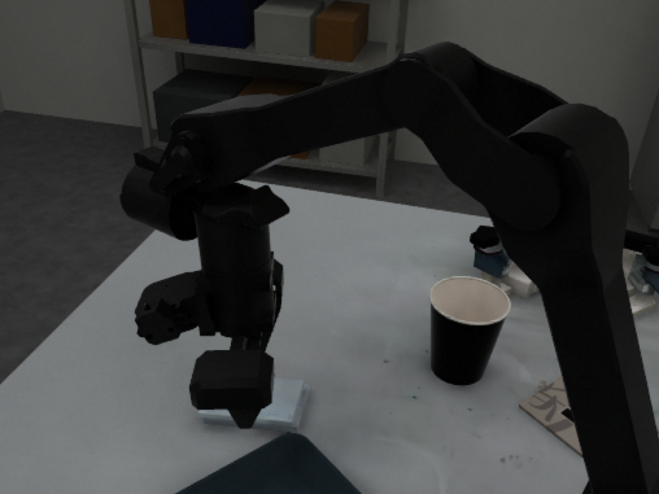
Question: What's the depth of the black paper cup @ (471, 339) in this frame in centimetres? No need to be exact.
Answer: 66

Question: What's the depth to point (378, 336) in centimetres? No need to be exact.
Answer: 77

Question: Does point (529, 314) lie farther from the camera than point (601, 161)? (yes/no)
Answer: yes

Question: Which is further off, point (103, 455) or point (143, 266)?
Answer: point (143, 266)

Question: Which is nearer in depth, point (625, 415) or point (116, 248)?
Answer: point (625, 415)

Question: Can you estimate how far the black paper cup @ (471, 339) is from point (625, 415) in centimetres? No need to be exact.
Answer: 32

